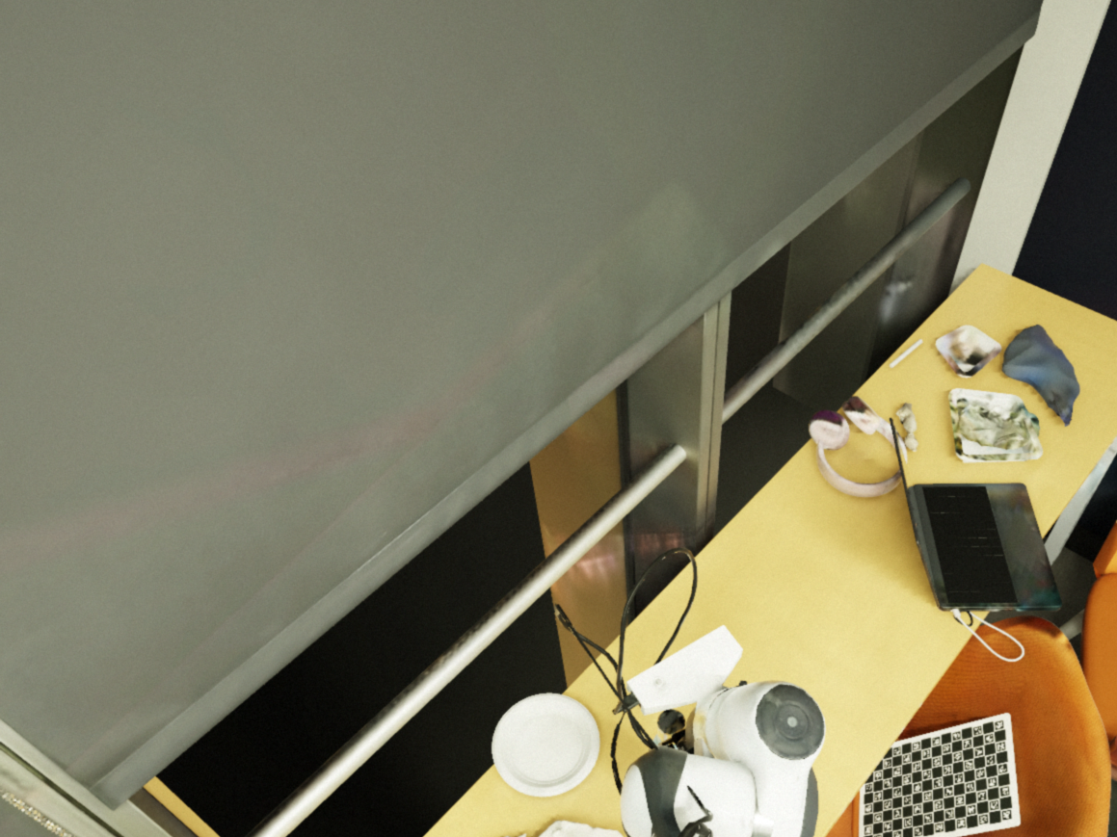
**Question:** What's the depth of the plastic container near [961, 399] in this frame?
**Answer:** 1.93 metres

**Question:** The white plate — how wide is it in reality?
**Answer:** 0.17 metres

**Question:** In this image, which is closer: the white plate or the pink headphones near [828, 437]?
**Answer:** The white plate

**Question:** Estimate depth: the chequered board near [924, 801].
**Answer:** 1.64 metres

